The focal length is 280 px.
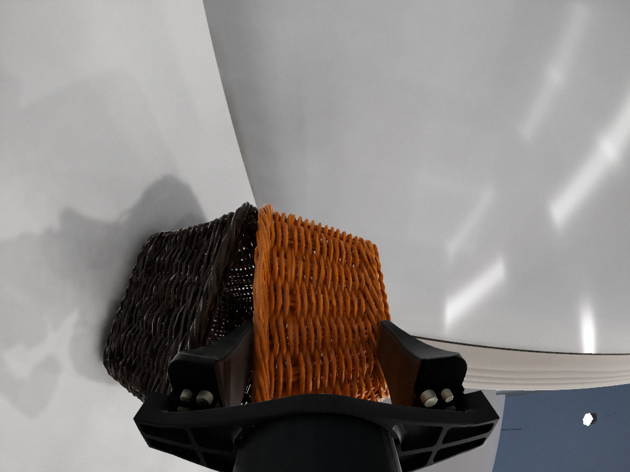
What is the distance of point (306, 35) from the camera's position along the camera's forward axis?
23.2 centimetres

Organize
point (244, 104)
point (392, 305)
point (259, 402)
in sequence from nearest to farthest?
point (259, 402)
point (244, 104)
point (392, 305)

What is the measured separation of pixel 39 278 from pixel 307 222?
0.201 m

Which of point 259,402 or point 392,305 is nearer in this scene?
point 259,402

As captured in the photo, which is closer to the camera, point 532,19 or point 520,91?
point 532,19

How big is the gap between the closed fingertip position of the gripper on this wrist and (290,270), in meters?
0.046

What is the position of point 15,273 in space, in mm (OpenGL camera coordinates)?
(-178, -23, -97)

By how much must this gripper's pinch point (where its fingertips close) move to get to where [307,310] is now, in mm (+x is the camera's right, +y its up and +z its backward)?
(-6, 16, -5)

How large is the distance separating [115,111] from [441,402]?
0.262 m

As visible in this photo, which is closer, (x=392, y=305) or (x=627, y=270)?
(x=627, y=270)

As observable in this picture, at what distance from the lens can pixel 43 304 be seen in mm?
120

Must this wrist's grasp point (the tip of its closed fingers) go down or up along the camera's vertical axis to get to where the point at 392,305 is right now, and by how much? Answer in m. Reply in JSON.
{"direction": "down", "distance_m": 0.137}

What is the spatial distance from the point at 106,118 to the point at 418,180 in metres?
0.361

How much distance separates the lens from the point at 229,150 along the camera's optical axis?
1.127 feet

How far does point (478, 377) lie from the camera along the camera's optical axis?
887 millimetres

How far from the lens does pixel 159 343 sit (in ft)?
0.540

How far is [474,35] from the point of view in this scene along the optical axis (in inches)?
7.16

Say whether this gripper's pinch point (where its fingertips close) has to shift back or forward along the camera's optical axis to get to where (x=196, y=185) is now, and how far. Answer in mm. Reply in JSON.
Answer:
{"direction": "forward", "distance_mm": 121}

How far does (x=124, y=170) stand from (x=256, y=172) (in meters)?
0.265

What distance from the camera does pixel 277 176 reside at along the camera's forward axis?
433 mm

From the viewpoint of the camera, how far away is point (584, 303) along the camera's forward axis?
0.497 m

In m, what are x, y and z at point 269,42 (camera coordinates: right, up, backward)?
(-0.048, 0.205, -0.245)

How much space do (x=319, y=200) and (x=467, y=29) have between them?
1.093ft

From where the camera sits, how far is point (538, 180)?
0.945 feet

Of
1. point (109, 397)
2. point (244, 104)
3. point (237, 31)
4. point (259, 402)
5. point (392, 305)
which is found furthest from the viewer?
point (392, 305)

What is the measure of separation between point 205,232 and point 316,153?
215 mm

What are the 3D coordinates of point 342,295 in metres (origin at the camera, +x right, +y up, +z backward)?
(0.019, -0.041, -0.192)
